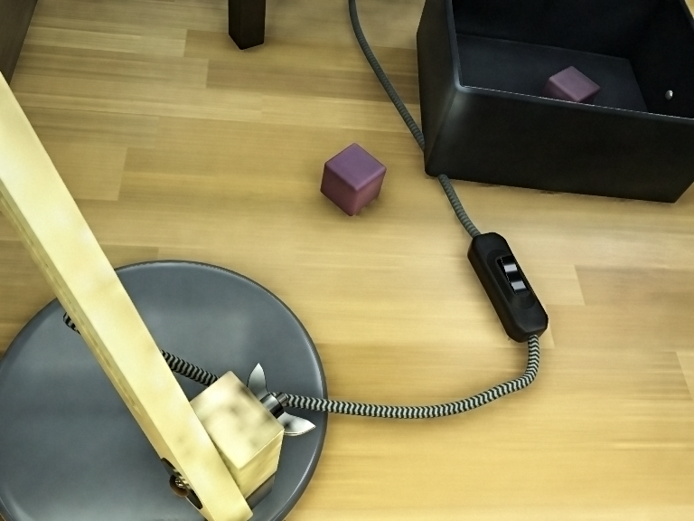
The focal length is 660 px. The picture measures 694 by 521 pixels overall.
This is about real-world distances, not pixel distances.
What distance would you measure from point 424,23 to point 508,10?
60 mm

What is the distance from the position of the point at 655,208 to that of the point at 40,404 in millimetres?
363

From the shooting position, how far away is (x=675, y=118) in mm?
355

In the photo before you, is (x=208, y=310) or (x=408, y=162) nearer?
(x=208, y=310)

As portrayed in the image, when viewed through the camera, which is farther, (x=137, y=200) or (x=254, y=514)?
(x=137, y=200)

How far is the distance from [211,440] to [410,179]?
0.228m

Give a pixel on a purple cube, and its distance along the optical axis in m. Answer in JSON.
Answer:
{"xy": [347, 180], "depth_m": 0.355}

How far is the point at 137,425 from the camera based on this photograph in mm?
283

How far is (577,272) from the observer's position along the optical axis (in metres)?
0.376

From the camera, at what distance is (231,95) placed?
1.356 feet

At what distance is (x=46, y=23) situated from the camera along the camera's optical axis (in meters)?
0.425

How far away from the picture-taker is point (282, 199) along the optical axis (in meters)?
0.374

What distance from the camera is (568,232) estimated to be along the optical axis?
391 mm

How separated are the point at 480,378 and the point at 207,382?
141 millimetres

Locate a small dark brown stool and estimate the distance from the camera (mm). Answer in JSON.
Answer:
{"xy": [248, 23], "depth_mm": 421}

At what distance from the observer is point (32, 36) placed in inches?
16.41

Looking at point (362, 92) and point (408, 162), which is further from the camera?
point (362, 92)

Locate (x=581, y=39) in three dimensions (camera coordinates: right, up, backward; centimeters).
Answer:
(16.7, 15.8, -46.9)

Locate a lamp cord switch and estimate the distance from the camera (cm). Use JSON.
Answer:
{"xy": [512, 298], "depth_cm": 33.8}

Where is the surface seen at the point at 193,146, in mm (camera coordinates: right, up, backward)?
(-90, 67, -386)
